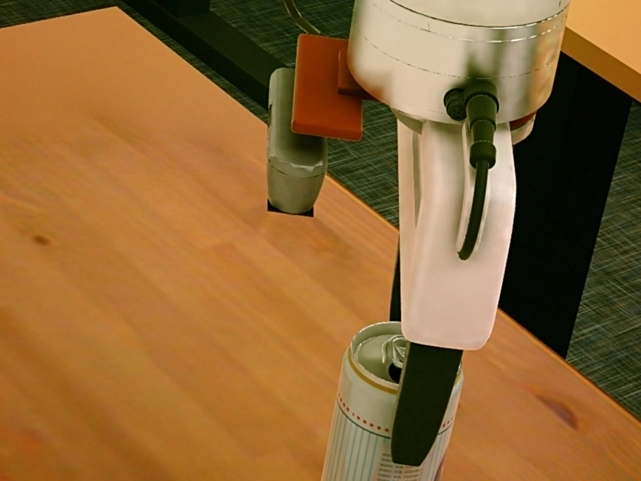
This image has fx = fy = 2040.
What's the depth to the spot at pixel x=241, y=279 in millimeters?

The distance from the camera to the spot at pixel x=241, y=279 is 1241 mm.

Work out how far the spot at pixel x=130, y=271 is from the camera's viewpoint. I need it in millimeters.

The spot at pixel x=130, y=271 sits 1231 mm from the camera.

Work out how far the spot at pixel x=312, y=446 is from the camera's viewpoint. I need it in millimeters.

The range from the camera to the spot at pixel x=312, y=446 is 1113 mm.

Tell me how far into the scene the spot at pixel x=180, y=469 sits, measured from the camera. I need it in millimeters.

Looking through the camera, the spot at pixel x=180, y=469 is about 1079 mm away.

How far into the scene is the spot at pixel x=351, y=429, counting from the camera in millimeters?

The range from the camera to the spot at pixel x=351, y=429 is 945 mm.

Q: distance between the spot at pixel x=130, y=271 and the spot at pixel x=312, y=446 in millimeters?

Between the spot at pixel x=130, y=271 and the spot at pixel x=312, y=446, the distance is 186 mm.

